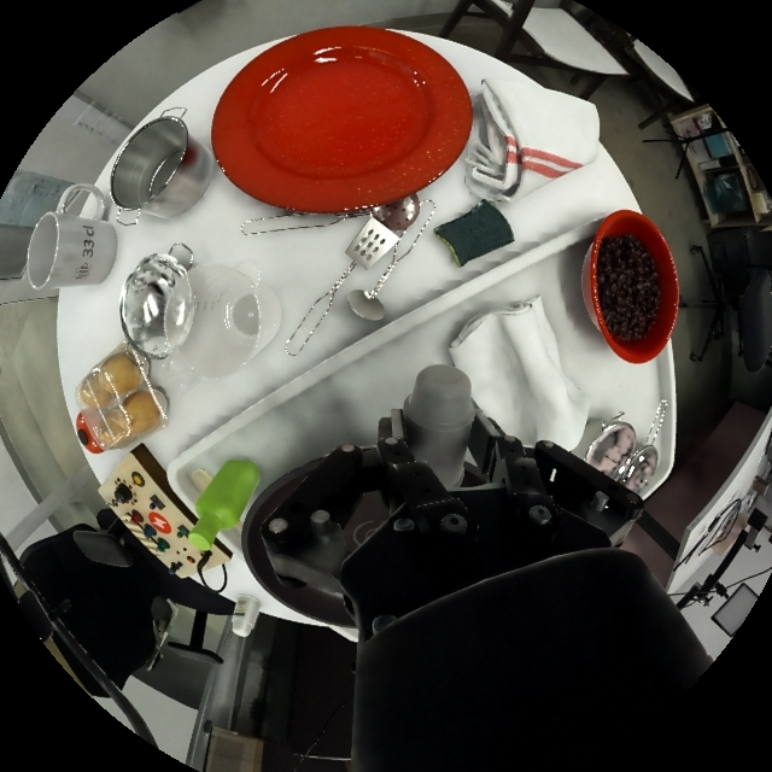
Q: Sideways adjustment for the translucent mug at x=87, y=252? Answer in centimeters. Format: JSON Positive means left.
A: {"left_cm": 33.7}
Q: Which way is the steel pot at x=147, y=161, left or right of the gripper jaws? Format: JSON
A: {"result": "left"}
Q: left or right to line up w/ the clear measuring jug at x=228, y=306? Format: JSON
A: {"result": "left"}
Q: sideways + vertical offset from gripper axis to the red oval plate at x=392, y=104
Answer in centimeters. Format: JSON Count left and down as positive.
A: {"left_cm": 1.8, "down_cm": -27.8}
Q: What is the depth gap between the gripper fingertips and the red oval plate at x=392, y=104, along the approach direction only? Answer in centimeters. Format: JSON
A: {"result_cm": 12.6}
Q: Distance from the jaw tips to the striped towel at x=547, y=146 along the approach axis? Answer in centimeters. Format: JSON
A: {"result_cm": 8.8}
Q: Along the gripper's forward direction, how far do the fingertips have left to the clear measuring jug? Answer in centimeters. Format: JSON
A: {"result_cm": 11.1}
